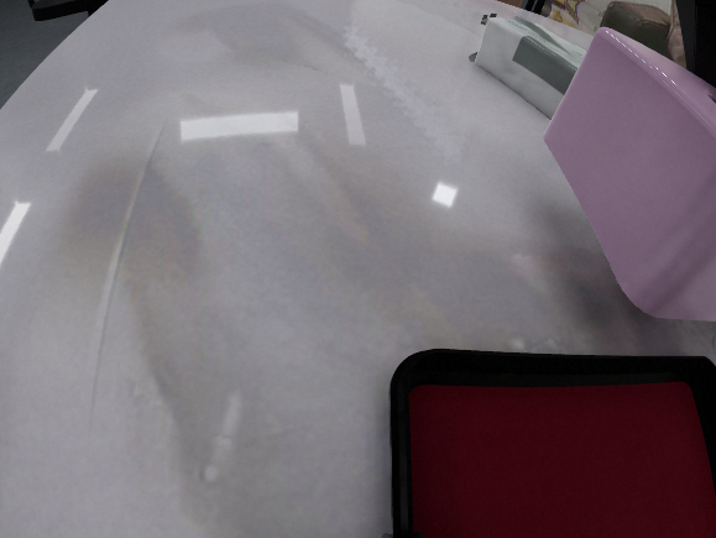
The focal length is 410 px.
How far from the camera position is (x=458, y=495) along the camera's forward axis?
0.11 metres

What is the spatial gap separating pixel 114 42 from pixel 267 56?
0.14 metres

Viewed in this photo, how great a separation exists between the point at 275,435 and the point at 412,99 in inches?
8.51

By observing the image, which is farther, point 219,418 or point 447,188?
point 447,188

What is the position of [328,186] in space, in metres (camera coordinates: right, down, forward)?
(-0.013, -0.038, 0.181)

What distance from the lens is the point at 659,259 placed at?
99 millimetres

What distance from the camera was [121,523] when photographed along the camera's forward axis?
0.09 metres

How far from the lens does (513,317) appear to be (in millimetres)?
155

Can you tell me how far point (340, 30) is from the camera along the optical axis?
0.31 meters

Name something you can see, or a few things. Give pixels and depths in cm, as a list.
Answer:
- pink tissue box [698, 200]: 8.4 cm

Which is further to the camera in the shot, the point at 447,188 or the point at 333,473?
the point at 447,188

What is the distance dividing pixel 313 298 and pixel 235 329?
0.099 feet

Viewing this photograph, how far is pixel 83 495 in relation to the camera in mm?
88

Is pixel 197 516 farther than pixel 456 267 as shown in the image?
No

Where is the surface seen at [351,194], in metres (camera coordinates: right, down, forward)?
(-0.003, -0.033, 0.181)

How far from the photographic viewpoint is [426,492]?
0.11m

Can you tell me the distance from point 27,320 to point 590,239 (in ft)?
0.87

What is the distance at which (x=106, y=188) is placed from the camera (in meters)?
0.16
